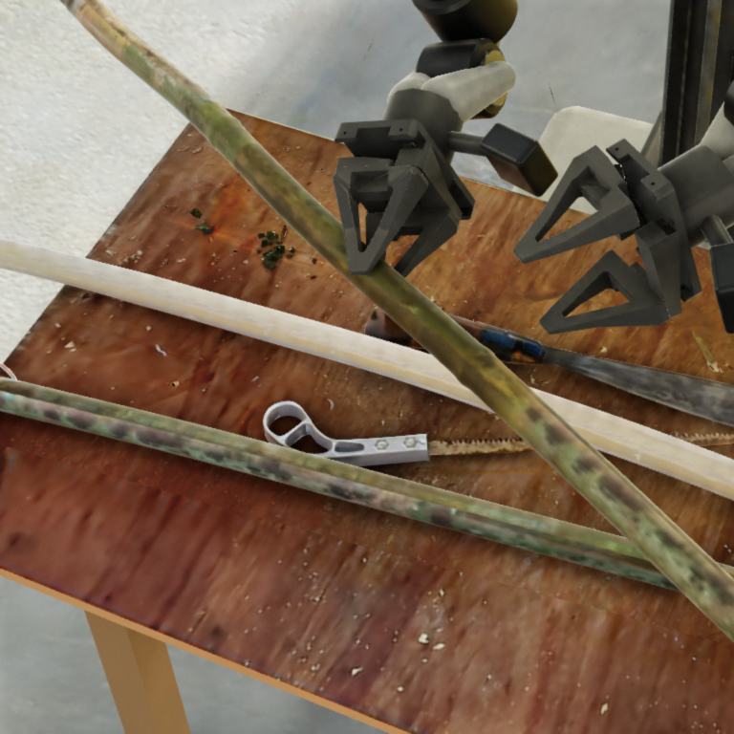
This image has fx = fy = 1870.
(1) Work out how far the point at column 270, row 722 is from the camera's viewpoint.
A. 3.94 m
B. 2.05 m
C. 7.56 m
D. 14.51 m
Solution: B.
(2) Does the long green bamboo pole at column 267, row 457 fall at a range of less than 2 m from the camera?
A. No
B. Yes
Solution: B.
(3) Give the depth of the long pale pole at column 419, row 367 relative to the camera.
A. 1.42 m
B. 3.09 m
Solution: A.
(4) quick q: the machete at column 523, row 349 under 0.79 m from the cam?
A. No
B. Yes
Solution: A.
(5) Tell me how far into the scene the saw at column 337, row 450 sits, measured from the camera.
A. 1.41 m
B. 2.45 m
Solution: A.
